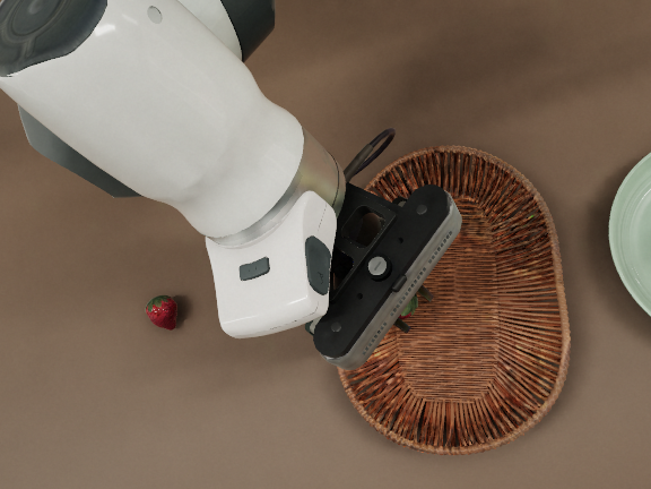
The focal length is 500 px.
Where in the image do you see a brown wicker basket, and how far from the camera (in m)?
[451, 365], 0.459 m

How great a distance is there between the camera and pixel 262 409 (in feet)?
1.656

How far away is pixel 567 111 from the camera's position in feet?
1.643

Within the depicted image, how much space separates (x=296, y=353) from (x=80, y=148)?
1.083 feet

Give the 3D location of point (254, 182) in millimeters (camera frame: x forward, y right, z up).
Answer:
(260, -36, 32)

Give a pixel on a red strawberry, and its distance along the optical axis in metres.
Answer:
(162, 315), 0.528 metres

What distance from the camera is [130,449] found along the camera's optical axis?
0.531 meters

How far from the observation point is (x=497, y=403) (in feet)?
1.438

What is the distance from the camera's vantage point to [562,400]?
0.436 m

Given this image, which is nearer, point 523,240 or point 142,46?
point 142,46

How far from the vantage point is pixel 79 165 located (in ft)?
0.898

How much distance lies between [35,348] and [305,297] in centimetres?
47.4

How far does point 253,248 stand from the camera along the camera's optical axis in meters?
0.284

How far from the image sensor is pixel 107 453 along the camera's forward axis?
0.536 m

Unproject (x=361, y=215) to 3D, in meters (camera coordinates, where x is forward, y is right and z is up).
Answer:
(0.313, 0.022, 0.018)

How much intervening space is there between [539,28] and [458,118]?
0.432 ft

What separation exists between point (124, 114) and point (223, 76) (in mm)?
48

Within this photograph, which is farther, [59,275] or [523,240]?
[59,275]

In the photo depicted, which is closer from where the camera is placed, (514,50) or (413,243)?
(413,243)
